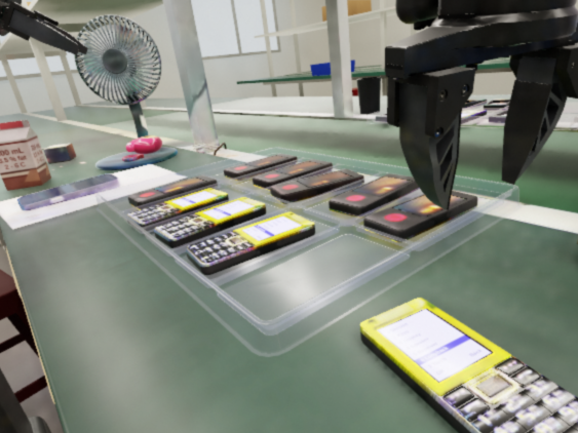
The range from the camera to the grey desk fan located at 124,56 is 35.4 inches.
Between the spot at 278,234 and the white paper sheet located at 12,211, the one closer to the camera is the spot at 278,234.
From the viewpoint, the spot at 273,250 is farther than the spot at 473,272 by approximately 3.1 inches.
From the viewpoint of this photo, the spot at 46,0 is 65.3 inches away.
